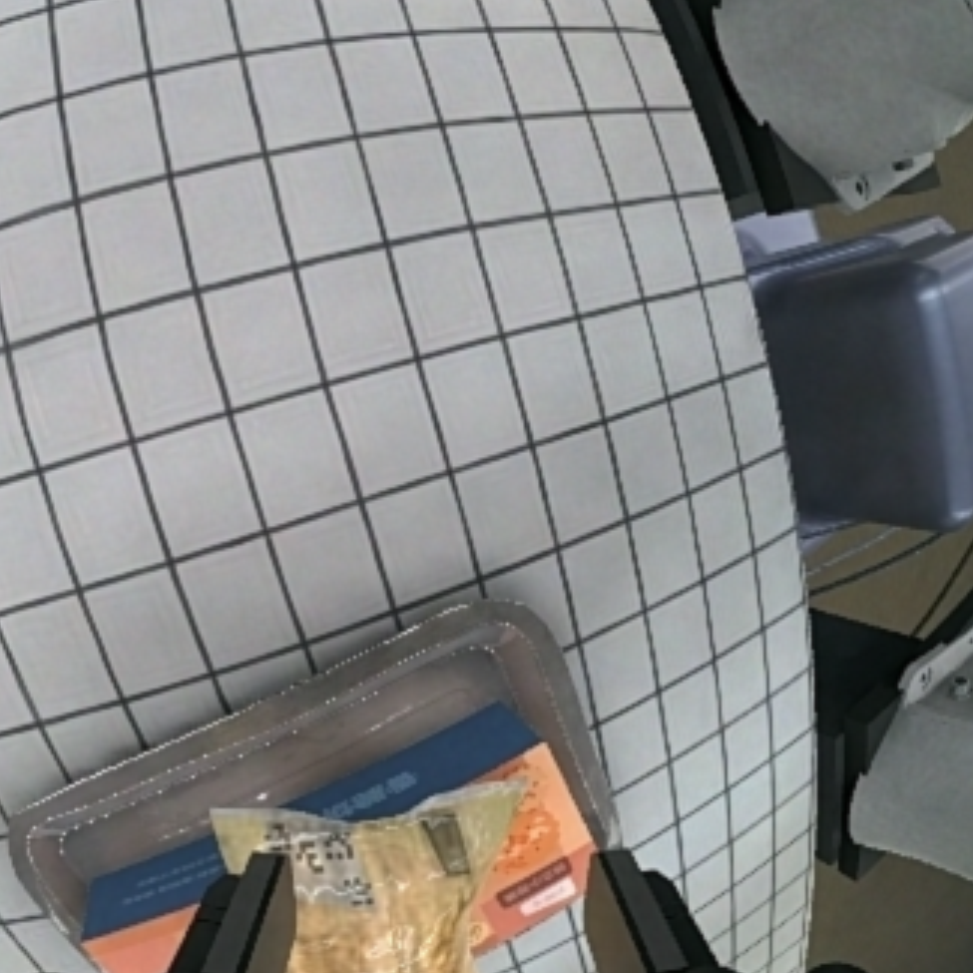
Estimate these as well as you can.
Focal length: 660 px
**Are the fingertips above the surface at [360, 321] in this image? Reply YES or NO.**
NO.

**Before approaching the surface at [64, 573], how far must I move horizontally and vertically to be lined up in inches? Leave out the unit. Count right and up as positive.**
(-5, +1)

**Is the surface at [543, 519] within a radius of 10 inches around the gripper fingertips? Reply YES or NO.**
YES.

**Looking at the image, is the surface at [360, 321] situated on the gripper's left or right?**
left

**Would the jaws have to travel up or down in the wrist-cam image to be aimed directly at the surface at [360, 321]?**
up

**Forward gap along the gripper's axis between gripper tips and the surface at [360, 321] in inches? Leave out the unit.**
6

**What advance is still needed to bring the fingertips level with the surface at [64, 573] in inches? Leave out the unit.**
5

